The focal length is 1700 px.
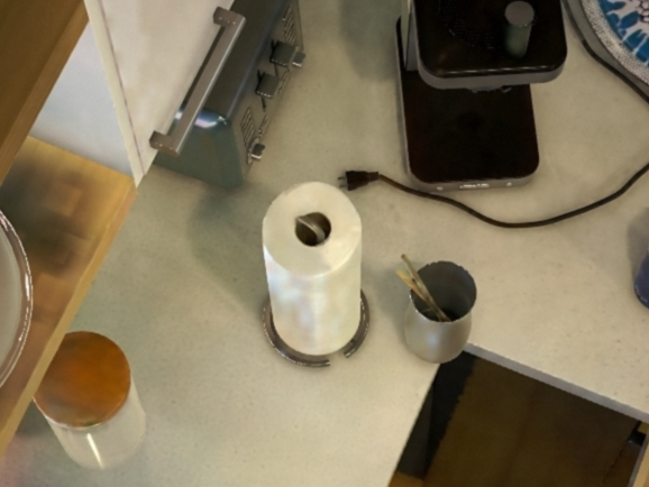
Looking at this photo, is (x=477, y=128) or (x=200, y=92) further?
(x=477, y=128)

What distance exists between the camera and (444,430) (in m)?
2.646

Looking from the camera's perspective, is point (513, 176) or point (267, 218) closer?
point (267, 218)

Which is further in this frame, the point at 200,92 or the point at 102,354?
the point at 102,354

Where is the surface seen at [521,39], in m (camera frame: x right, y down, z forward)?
(0.225, -0.232, 1.943)

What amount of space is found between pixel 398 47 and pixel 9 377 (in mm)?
902

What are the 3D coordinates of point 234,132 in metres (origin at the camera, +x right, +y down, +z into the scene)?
(-0.114, -0.140, 2.154)

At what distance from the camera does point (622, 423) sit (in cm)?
229.8

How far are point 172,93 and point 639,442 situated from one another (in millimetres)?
953

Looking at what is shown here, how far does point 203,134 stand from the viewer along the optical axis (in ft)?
7.039

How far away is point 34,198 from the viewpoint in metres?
1.712

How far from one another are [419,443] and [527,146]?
548 millimetres

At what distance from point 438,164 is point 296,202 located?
0.351 meters

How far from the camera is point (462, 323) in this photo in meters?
2.100

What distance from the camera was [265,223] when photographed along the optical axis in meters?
1.966

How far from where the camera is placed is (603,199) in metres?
2.258

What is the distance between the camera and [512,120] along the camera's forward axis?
2294 mm
